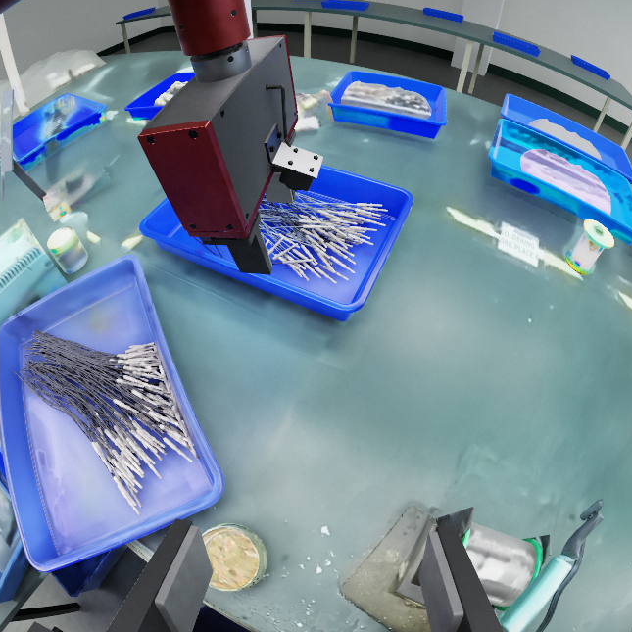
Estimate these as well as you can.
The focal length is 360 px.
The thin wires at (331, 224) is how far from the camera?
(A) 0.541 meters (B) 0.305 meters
A
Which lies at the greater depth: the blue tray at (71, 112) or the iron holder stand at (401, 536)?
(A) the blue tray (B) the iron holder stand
A
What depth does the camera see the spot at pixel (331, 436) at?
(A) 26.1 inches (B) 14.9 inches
B
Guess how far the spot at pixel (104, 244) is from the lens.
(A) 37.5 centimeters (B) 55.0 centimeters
B
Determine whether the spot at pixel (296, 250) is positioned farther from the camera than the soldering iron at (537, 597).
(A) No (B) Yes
B
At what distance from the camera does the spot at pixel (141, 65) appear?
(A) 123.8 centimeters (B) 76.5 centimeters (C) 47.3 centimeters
A
